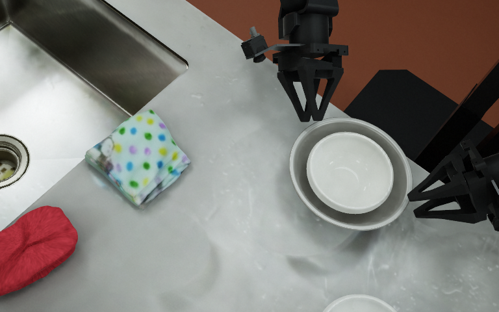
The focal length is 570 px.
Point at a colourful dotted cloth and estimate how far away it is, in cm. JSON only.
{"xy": [147, 149], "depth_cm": 79.2}
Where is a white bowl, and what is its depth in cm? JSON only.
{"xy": [342, 166], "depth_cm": 84.5}
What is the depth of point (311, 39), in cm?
78.8
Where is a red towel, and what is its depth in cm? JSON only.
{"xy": [52, 231], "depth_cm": 71.1}
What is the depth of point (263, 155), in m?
0.850
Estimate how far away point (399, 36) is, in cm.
212.1
